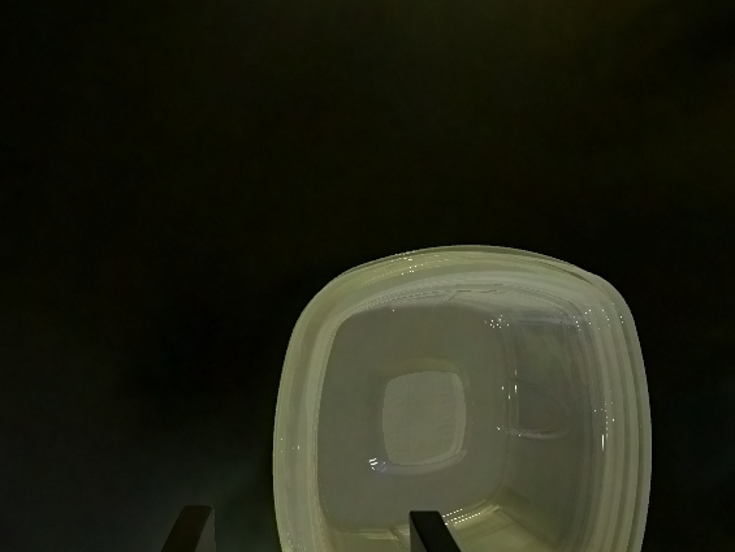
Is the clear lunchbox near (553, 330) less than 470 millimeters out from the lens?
Yes.
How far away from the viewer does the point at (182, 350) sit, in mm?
178 millimeters.
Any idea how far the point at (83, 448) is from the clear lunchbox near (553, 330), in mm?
243 millimeters.
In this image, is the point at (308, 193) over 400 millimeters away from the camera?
No.
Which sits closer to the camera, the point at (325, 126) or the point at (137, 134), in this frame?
The point at (137, 134).
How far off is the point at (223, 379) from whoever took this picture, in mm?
186 millimeters.
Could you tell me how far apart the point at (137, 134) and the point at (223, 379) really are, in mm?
128 millimeters.
